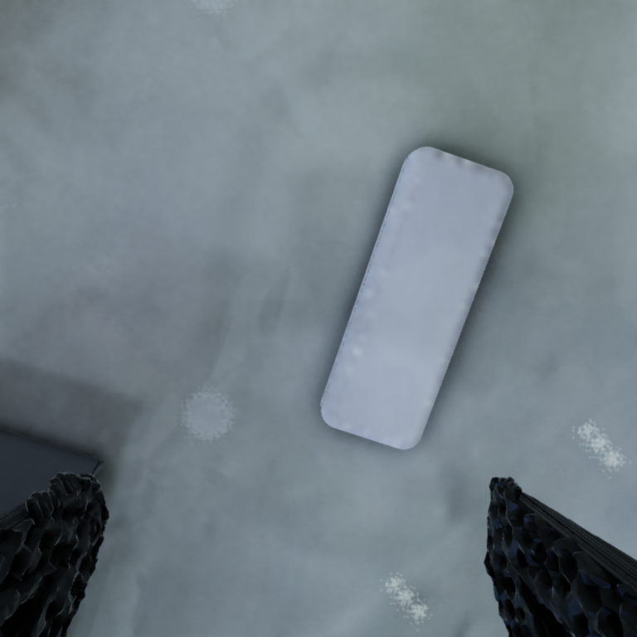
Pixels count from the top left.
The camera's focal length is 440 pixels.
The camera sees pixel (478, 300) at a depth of 21.5 cm.
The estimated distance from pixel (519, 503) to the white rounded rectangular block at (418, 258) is 12.9 cm.
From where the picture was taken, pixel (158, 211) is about 21.0 cm away.
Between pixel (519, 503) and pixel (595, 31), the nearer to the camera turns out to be pixel (519, 503).
